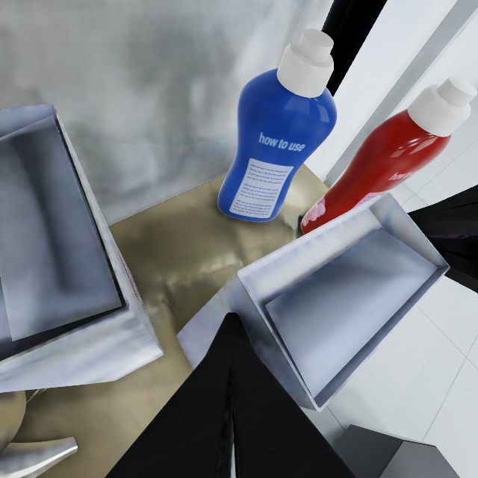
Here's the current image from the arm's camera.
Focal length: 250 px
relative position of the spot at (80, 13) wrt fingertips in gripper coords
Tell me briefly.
Go 4.6 in left, 6.0 in up and 6.8 in forward.
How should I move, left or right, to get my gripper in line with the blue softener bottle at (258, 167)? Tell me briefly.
The blue softener bottle at (258, 167)? right.
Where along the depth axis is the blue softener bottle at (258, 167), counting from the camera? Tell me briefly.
Around 11.0 in.
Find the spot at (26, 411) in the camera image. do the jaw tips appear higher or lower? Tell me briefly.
The jaw tips are higher in the camera image.
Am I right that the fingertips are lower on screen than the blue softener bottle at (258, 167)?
Yes.
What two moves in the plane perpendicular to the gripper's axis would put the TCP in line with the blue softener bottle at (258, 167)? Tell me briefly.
It's 1.2 in right and 1.2 in up.
